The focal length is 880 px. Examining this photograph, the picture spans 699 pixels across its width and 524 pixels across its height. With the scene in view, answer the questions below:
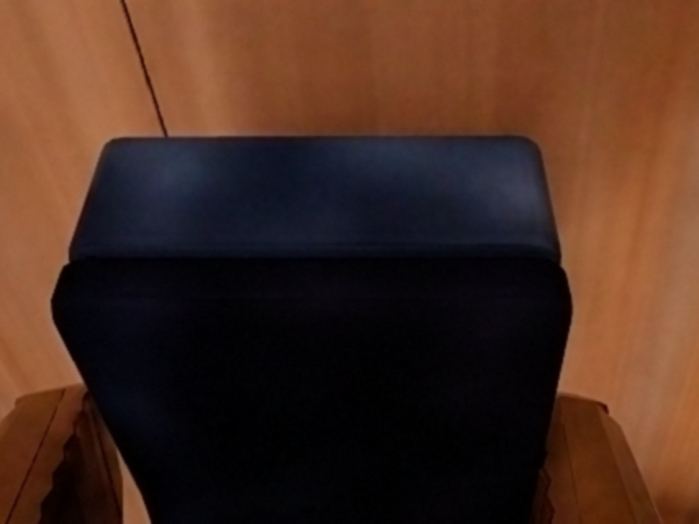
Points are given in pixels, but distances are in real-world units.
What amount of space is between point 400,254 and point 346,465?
3.4 cm

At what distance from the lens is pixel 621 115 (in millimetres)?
167

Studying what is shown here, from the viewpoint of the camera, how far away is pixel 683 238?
19.0 cm

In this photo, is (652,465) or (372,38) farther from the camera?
(652,465)

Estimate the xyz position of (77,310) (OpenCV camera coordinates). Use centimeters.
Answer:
(-3.0, 0.5, 9.6)

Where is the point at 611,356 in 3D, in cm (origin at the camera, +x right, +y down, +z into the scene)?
(6.6, 2.4, 22.1)

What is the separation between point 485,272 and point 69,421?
67 millimetres

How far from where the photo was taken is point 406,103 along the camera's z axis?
166mm

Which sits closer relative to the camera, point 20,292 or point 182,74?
point 182,74

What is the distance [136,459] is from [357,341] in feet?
0.129

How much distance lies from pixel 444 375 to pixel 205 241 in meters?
0.032

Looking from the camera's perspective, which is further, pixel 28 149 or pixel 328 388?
pixel 28 149

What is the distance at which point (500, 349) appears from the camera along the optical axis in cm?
9.9

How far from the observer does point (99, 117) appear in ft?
0.559

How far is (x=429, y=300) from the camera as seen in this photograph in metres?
0.094

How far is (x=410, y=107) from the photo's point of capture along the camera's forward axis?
0.167m

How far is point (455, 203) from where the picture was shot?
10.3 cm
